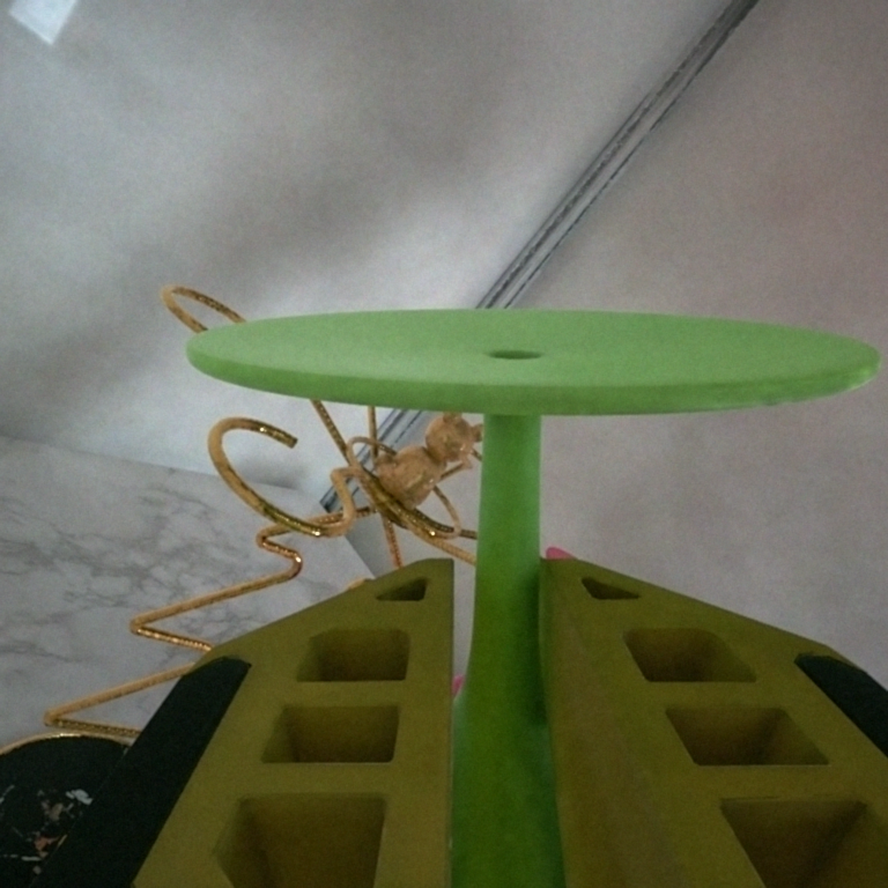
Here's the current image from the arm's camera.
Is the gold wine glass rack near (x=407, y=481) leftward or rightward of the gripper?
Looks like left.
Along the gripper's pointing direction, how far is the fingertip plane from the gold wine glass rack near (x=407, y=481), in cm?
Roughly 15.9 cm ahead of the tips.
